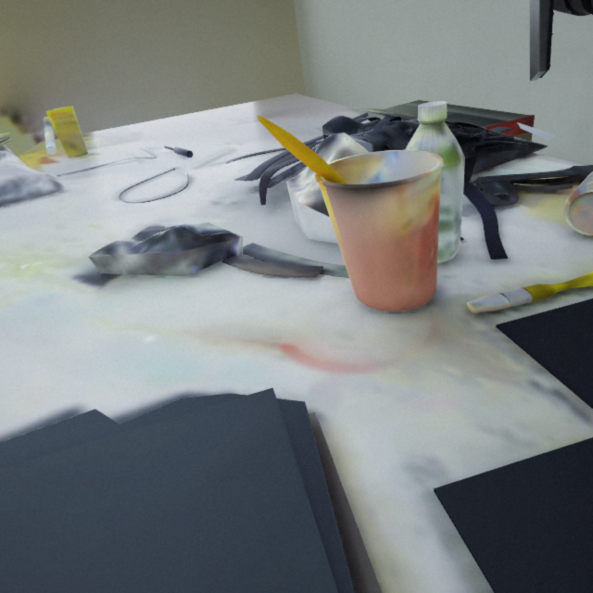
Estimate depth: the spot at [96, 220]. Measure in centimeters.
Looking through the camera, the spot at [96, 220] is about 86.6 cm away.
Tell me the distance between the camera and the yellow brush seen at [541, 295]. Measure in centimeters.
By my estimate, the yellow brush seen at [541, 295] is 39.3 cm from the camera.
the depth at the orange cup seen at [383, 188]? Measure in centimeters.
The orange cup seen at [383, 188] appears at a camera distance of 34.2 cm.
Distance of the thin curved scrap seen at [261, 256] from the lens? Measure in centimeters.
The camera sees the thin curved scrap seen at [261, 256] at a depth of 58.0 cm.
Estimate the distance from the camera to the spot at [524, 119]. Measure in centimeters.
The distance from the camera to the spot at [524, 119] is 128.6 cm.
